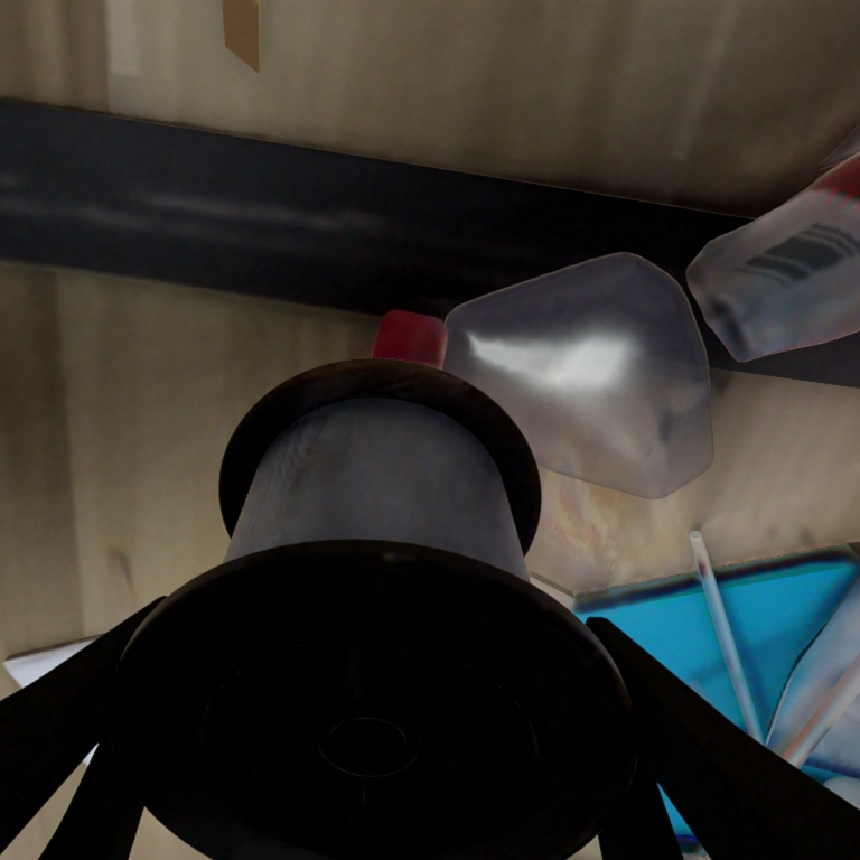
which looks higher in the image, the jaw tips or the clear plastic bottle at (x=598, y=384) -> In the image, the clear plastic bottle at (x=598, y=384) appears higher than the jaw tips.
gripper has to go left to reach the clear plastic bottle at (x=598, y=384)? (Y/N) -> N.
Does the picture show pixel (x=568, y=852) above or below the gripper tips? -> Pixel (x=568, y=852) appears below the gripper tips in the picture.
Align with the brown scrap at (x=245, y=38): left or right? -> Looks like left.
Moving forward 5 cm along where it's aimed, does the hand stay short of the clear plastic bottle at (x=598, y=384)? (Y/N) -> Y.
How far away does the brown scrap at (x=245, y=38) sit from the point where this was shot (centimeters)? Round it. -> 18 cm.
